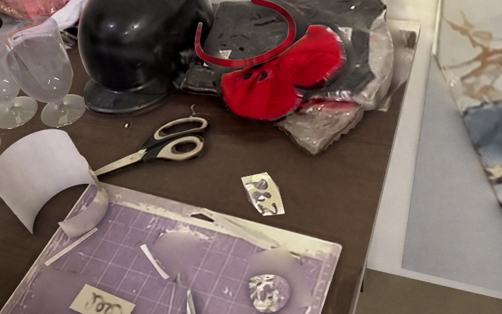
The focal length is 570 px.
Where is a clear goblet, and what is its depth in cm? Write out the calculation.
Location: (43, 69)
Edges: (26, 39), (68, 124)
Apparent span = sqrt((68 - 26)**2 + (124 - 39)**2) = 95 px
Actual span ~ 12.6 cm
Depth = focal length * actual span / apparent span = 570 * 12.6 / 95 = 75.6 cm
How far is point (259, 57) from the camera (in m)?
0.733
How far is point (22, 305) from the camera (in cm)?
61.4
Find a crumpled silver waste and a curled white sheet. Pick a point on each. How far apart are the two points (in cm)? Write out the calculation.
Crumpled silver waste: pixel (265, 293), depth ~ 57.5 cm
Curled white sheet: pixel (49, 161), depth ~ 68.0 cm
Gap across the image ~ 28.7 cm
Depth gap = 68.0 - 57.5 = 10.5 cm
Distance = sqrt(gap across the image**2 + depth gap**2) = sqrt(28.7**2 + 10.5**2) = 30.6 cm
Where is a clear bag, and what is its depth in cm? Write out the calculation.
Location: (329, 118)
Edges: (292, 140), (345, 100)
Apparent span = sqrt((345 - 292)**2 + (140 - 100)**2) = 66 px
Actual span ~ 8.6 cm
Depth = focal length * actual span / apparent span = 570 * 8.6 / 66 = 74.3 cm
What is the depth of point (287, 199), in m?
0.663
